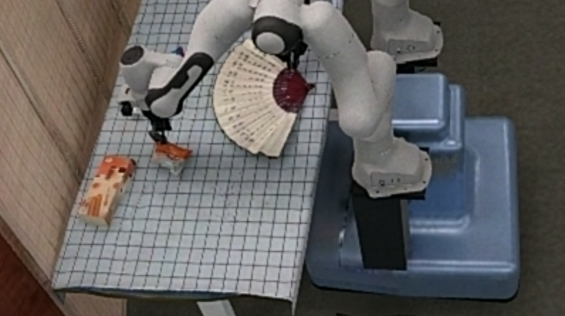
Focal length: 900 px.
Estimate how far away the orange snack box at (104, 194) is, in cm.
277.5
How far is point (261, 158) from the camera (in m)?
2.67
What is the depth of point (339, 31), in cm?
210.2
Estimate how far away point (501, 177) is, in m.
3.03
